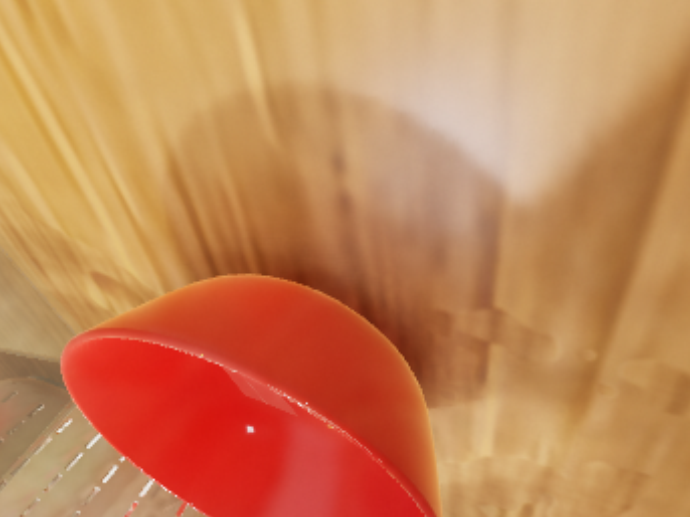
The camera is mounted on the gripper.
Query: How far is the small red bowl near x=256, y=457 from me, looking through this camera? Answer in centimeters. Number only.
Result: 14.7
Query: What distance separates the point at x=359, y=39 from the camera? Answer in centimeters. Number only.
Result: 7.8
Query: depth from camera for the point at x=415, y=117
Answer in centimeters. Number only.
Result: 8.3
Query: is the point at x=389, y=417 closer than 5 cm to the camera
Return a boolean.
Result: false
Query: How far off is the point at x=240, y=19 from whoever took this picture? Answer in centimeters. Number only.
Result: 8.4
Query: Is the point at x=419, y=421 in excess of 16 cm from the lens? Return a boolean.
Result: false
